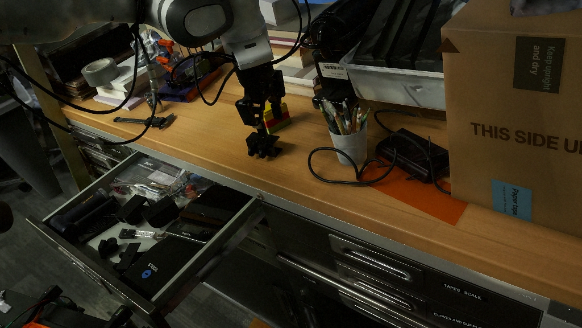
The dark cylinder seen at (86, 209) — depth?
112.8cm
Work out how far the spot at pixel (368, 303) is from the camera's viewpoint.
89.7cm
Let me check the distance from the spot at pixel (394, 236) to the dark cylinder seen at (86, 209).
83.3cm
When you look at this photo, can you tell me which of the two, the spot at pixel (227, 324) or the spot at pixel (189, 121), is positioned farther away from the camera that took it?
the spot at pixel (227, 324)
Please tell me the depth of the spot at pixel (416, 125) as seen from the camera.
91.6cm
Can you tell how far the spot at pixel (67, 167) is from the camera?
153.0cm
